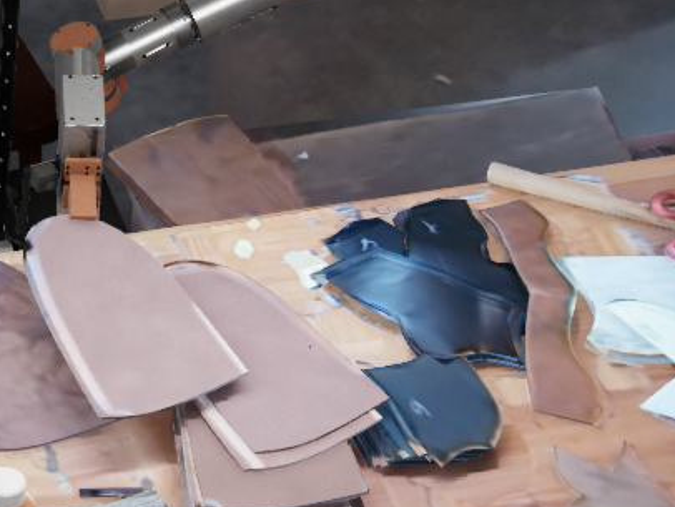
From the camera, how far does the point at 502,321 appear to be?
4.540 m

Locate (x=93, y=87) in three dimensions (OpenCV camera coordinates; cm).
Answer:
(-25.8, -17.6, 454.5)

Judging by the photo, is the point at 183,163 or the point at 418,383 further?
the point at 183,163

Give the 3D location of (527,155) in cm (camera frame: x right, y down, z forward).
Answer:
(23.4, -12.0, 526.0)

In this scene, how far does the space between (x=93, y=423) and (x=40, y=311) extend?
0.177 meters

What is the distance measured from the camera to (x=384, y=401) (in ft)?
14.384

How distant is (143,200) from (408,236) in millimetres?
566

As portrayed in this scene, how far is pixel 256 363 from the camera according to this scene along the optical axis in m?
4.406

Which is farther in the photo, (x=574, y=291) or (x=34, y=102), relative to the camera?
(x=34, y=102)

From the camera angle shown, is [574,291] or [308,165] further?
[308,165]

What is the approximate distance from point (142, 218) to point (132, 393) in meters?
0.810

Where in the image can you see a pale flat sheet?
(594, 280)

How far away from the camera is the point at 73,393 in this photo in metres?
4.419

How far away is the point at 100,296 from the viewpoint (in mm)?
4413

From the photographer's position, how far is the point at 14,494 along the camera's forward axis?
4.010 m

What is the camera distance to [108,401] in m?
4.307

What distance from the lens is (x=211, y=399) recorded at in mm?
4358

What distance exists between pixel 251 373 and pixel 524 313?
33.7 cm
